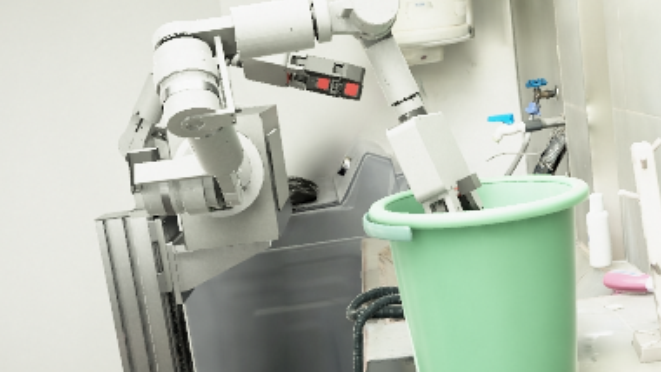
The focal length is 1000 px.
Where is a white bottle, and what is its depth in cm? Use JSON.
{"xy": [602, 249], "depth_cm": 208.3}
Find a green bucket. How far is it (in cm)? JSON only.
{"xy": [503, 325], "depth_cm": 135.0}
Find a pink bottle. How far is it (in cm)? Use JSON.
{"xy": [618, 277], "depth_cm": 187.5}
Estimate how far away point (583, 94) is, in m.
2.106
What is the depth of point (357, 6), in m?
1.353
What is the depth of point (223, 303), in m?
2.809
